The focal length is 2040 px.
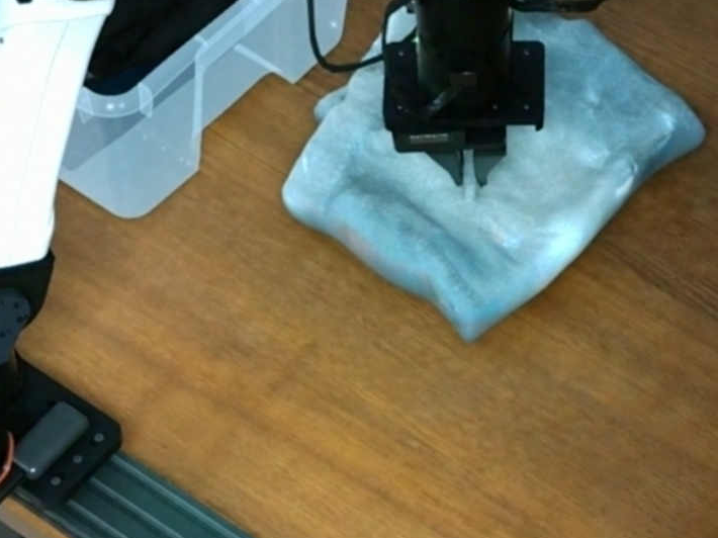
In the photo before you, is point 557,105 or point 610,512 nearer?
point 610,512

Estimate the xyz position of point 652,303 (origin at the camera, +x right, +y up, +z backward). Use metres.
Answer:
(0.196, -0.023, -1.355)

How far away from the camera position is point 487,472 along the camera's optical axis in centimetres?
127.3

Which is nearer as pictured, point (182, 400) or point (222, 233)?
point (182, 400)

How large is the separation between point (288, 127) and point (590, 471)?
34.8 cm

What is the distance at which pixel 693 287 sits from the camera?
136.3 cm

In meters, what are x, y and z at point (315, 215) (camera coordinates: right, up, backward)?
(-0.029, 0.036, -1.368)

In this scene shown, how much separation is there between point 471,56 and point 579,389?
0.760 ft

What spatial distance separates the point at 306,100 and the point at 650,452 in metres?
0.37

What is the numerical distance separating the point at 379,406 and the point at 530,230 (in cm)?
16.2

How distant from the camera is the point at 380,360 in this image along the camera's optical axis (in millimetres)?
1326

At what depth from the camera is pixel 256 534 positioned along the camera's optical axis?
124.6cm

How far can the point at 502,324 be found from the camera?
52.93 inches

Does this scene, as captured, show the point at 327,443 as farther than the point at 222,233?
No

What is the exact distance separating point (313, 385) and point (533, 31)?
0.997 feet

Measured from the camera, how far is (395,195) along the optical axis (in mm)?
1354

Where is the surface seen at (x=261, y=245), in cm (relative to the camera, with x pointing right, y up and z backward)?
(-6.6, 1.6, -138.6)

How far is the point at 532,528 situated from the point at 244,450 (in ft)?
0.61

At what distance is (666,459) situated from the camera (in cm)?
127.9

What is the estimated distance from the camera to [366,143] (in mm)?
1392

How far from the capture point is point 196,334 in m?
1.34
